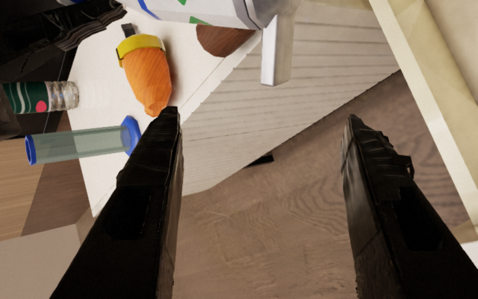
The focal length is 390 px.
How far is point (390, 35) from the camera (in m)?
0.298
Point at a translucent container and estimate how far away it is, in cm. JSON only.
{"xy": [36, 146], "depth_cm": 50.6}
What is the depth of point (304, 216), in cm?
94.3
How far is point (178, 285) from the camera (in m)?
1.609
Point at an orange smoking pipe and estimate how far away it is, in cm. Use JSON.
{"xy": [153, 70], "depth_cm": 43.6}
